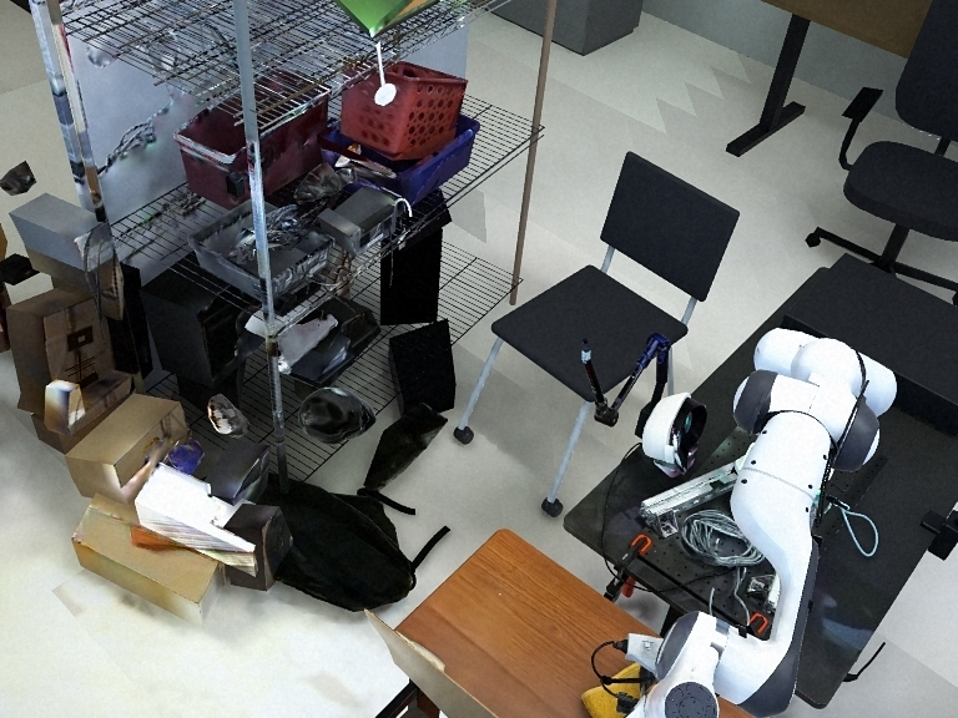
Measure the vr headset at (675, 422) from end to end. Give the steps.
True size ≈ 17.7 cm
Edge pixels: (660, 468), (686, 392)
Apparent size = √((686 - 660)² + (468 - 392)²) = 80 px
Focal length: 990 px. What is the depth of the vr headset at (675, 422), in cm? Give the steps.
Depth = focal length · true size / apparent size = 990 · 17.7 / 80 = 219.0 cm
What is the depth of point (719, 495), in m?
2.098
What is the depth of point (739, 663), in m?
1.353
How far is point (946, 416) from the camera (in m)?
2.280
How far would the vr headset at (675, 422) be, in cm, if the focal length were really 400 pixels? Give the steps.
Depth = focal length · true size / apparent size = 400 · 17.7 / 80 = 88.5 cm
